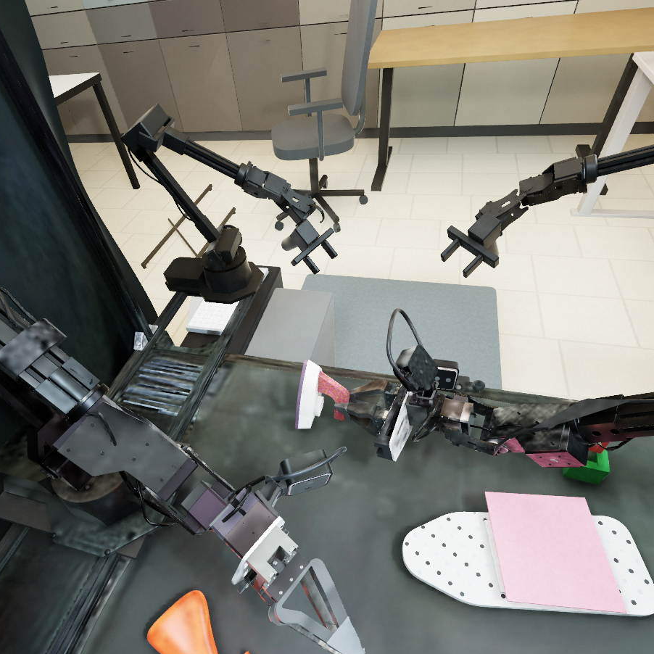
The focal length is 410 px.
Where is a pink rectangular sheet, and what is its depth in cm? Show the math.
Location: (549, 539)
Endpoints: (552, 606), (559, 496)
Apparent span = √((559 - 552)² + (606 - 496)²) = 110 px
Physical span ≈ 13.5 cm
Depth = focal length · physical span / apparent span = 410 · 13.5 / 110 = 50.3 cm
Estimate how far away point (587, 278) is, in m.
1.97
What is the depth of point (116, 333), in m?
0.84
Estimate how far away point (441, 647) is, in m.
0.48
